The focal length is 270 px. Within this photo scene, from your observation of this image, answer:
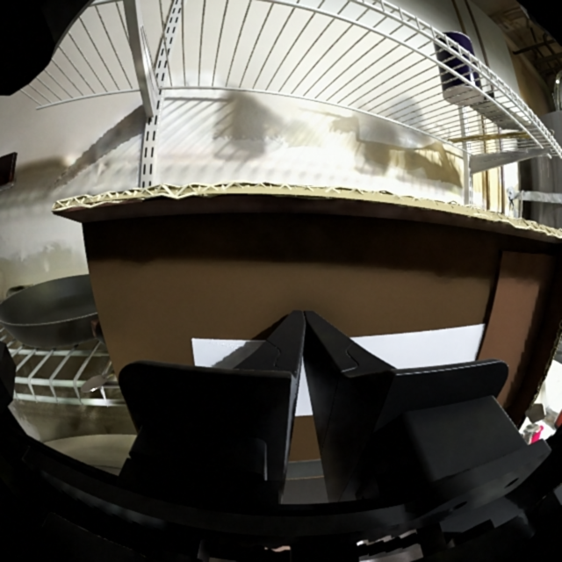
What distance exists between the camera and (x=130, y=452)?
34mm

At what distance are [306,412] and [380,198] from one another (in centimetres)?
10.9

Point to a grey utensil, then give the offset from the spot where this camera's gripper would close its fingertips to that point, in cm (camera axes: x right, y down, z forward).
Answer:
(102, 380), offset (-14.2, 5.7, 4.7)

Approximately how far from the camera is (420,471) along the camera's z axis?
28 millimetres

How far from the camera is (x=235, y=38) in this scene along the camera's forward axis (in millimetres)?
394

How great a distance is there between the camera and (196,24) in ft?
1.18

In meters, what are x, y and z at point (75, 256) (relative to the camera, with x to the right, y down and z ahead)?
(-0.394, -0.046, 0.402)

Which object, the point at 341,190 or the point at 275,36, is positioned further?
the point at 275,36

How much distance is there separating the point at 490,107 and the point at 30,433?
4.395ft

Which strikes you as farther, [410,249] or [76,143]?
[76,143]

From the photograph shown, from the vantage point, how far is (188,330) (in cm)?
11.1

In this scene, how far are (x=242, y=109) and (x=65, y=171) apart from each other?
1.212 ft

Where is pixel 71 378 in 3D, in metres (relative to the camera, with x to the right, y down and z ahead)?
(-0.468, 0.217, 0.437)

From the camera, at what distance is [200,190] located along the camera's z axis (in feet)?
0.25

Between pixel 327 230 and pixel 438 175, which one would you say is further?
pixel 438 175

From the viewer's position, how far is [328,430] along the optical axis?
0.212ft

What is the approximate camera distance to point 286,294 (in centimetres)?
10.8
